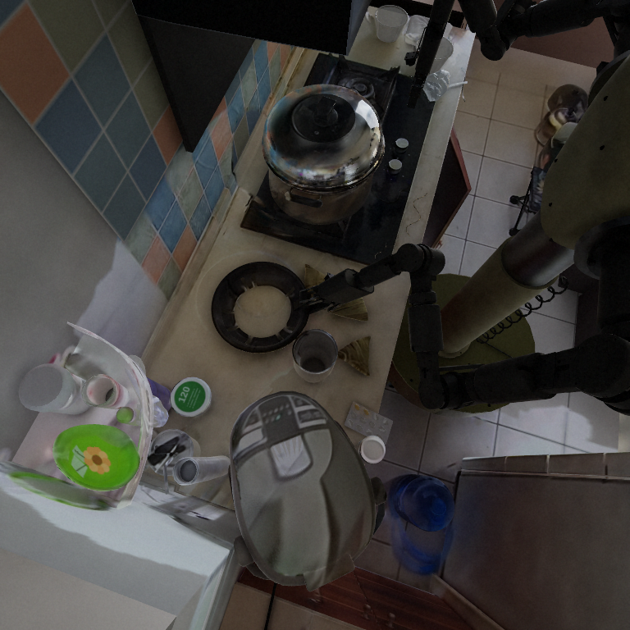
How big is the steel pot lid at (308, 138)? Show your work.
Actual span: about 29.3 cm
Edges: (262, 138), (383, 138)
Span in the image = 383 - 262 = 121 px
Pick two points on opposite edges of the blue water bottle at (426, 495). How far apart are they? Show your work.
Actual span: about 18.4 cm
Edges: (411, 523), (437, 478)
Span in the image = sqrt((437 - 411)^2 + (523 - 478)^2) = 52 px
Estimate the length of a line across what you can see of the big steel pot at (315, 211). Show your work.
Actual span: about 26.2 cm
Edges: (271, 194), (366, 200)
Span in the image = sqrt((366 - 271)^2 + (200 - 194)^2) = 95 px
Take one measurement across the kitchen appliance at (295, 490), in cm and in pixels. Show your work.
Actual span: about 23.3 cm
Edges: (232, 496), (382, 484)
Span in the image = sqrt((382 - 232)^2 + (496 - 484)^2) = 150 px
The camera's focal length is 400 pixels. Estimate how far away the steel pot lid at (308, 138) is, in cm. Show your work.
Distance from the camera = focal length * actual span / span in the image = 400 * 29.3 / 121 = 96.9 cm
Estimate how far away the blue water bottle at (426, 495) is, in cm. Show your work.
Distance from the camera = focal length * actual span / span in the image = 400 * 18.4 / 52 = 141.5 cm
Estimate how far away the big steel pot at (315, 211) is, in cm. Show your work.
Distance from the camera = focal length * actual span / span in the image = 400 * 26.2 / 95 = 110.3 cm
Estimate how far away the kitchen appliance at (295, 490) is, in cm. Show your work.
Distance from the camera = focal length * actual span / span in the image = 400 * 23.3 / 150 = 62.1 cm
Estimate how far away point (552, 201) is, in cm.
73.8
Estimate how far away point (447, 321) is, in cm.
134.6
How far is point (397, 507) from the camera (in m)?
1.573
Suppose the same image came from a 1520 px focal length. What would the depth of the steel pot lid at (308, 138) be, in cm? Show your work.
Distance from the camera = focal length * actual span / span in the image = 1520 * 29.3 / 121 = 368.1 cm
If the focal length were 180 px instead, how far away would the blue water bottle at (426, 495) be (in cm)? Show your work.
Distance from the camera = focal length * actual span / span in the image = 180 * 18.4 / 52 = 63.7 cm
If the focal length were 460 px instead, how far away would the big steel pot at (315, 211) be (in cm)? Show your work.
Distance from the camera = focal length * actual span / span in the image = 460 * 26.2 / 95 = 126.9 cm
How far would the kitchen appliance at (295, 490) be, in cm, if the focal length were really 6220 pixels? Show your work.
Distance from the camera = focal length * actual span / span in the image = 6220 * 23.3 / 150 = 966.2 cm
